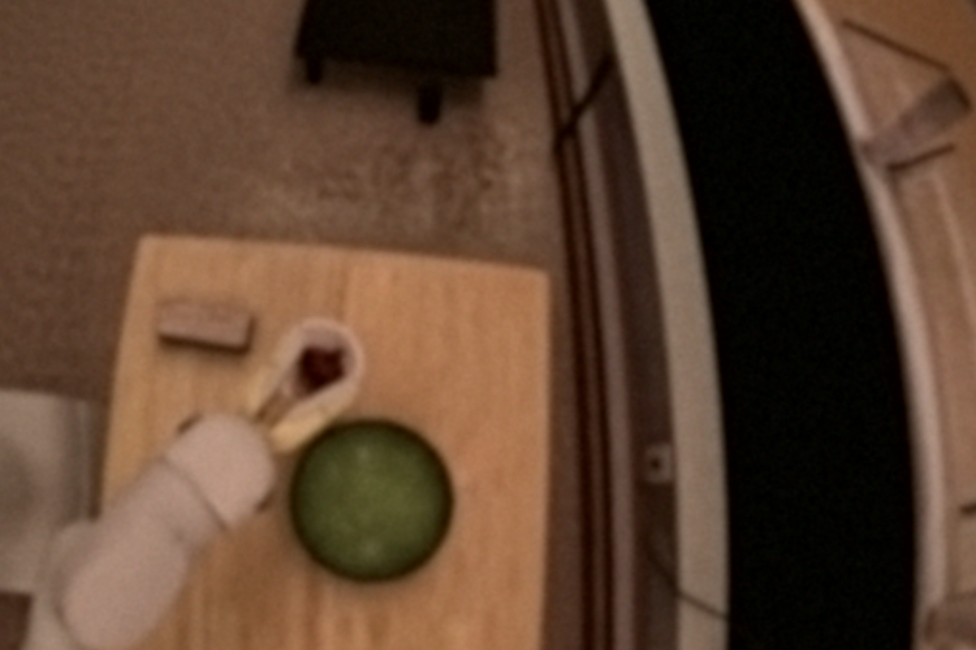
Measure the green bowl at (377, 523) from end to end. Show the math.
True span ≈ 20.6 cm
Endpoints: (289, 501), (455, 501)
Span in the image = 455 − 289 = 166 px
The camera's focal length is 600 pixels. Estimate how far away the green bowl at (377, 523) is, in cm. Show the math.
Distance = focal length × true span / span in the image = 600 × 20.6 / 166 = 74.5 cm
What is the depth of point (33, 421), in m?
0.862
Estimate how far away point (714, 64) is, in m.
0.943
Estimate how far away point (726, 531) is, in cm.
89.6
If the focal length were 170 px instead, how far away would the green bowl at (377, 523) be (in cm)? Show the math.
Distance = focal length × true span / span in the image = 170 × 20.6 / 166 = 21.1 cm
